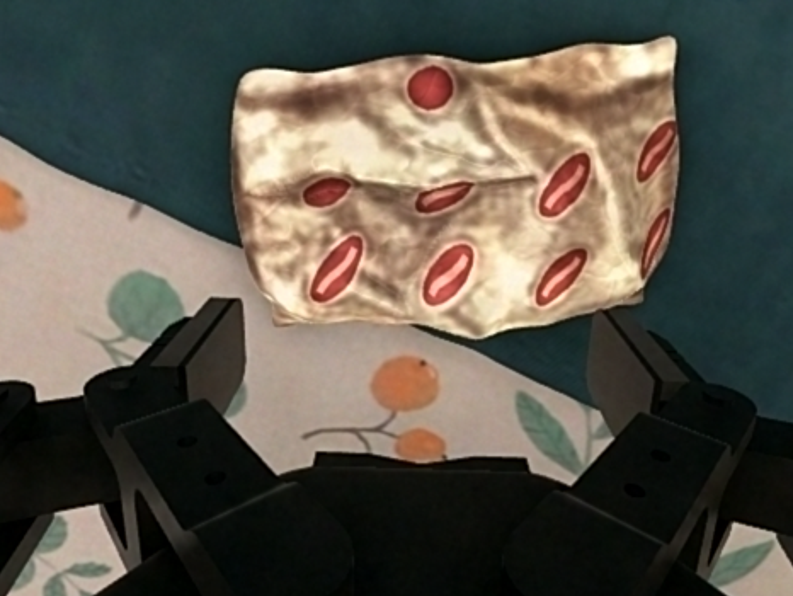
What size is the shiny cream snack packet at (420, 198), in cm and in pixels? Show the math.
Actual span: about 15.4 cm
Edge pixels: (235, 212), (677, 179)
Apparent span = sqrt((677 - 235)^2 + (212 - 179)^2) = 443 px
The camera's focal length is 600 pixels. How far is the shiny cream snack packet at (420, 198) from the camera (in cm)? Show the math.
Depth = focal length * actual span / apparent span = 600 * 15.4 / 443 = 20.9 cm
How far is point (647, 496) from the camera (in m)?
0.070
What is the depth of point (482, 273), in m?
0.202
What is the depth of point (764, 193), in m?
0.223
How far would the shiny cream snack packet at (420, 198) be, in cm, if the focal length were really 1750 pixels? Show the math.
Depth = focal length * actual span / apparent span = 1750 * 15.4 / 443 = 60.8 cm
